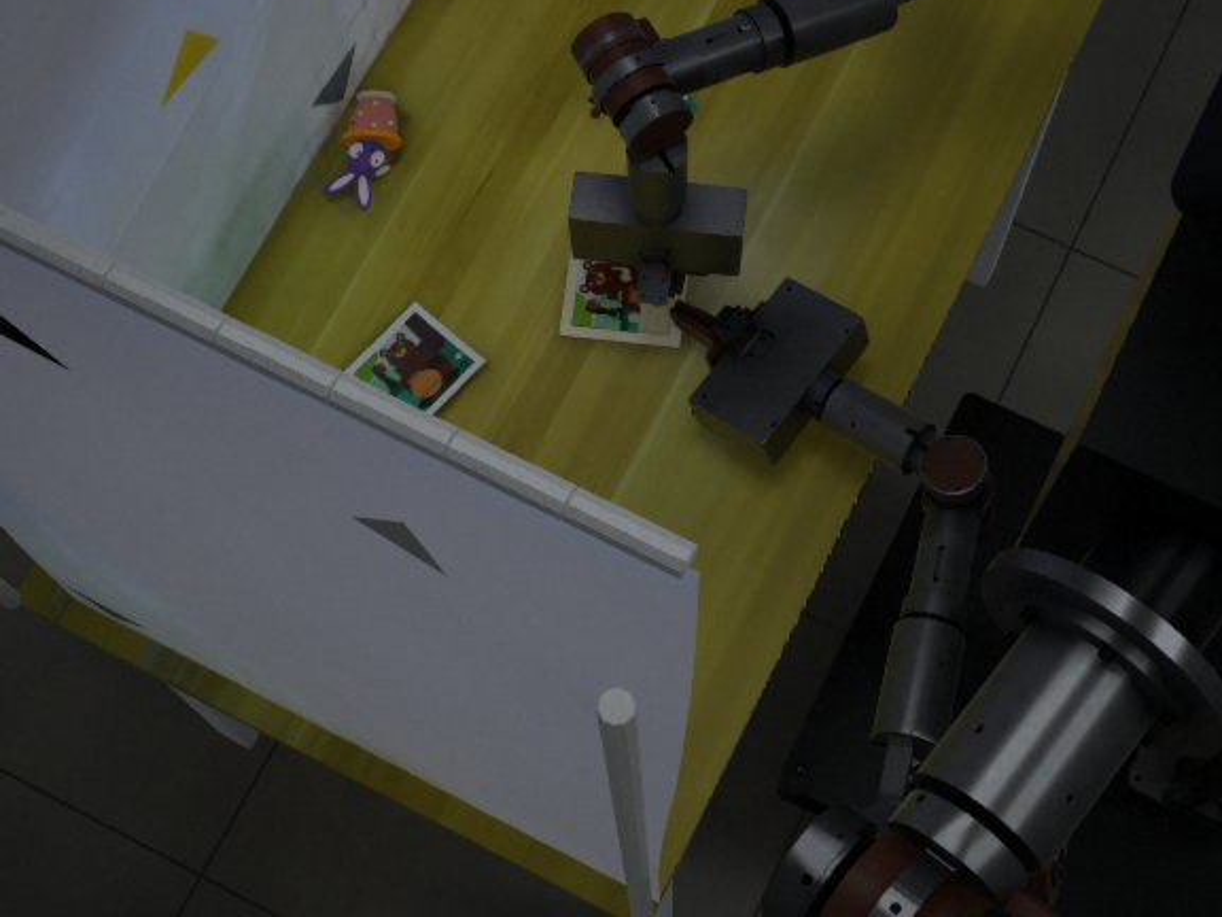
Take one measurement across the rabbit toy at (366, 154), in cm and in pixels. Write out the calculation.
True size ≈ 9.6 cm
Opposite edges: (354, 187), (389, 93)
Size in pixels = sqrt((389 - 354)^2 + (187 - 93)^2) = 100 px
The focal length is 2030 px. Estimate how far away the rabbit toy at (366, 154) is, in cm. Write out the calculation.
Depth = focal length * true size / size in pixels = 2030 * 9.6 / 100 = 194.9 cm
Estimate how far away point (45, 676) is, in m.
2.460
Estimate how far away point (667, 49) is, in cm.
154.2
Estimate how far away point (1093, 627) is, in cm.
118.2
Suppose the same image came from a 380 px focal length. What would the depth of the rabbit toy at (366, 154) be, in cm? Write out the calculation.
Depth = focal length * true size / size in pixels = 380 * 9.6 / 100 = 36.5 cm
